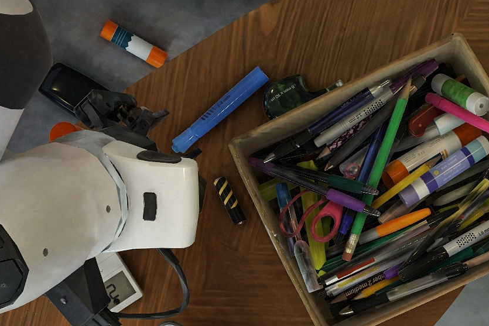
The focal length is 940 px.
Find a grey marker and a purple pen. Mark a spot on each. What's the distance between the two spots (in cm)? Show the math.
Grey marker: pixel (339, 128), depth: about 87.6 cm
Purple pen: pixel (296, 178), depth: about 87.8 cm
Offset across the image: about 6.2 cm
Depth offset = 87.8 - 87.6 = 0.2 cm
Total distance = sqrt(offset across the image^2 + depth offset^2) = sqrt(6.2^2 + 0.2^2) = 6.2 cm
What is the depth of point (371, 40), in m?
0.950
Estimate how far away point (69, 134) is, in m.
0.696
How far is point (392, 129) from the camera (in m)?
0.860
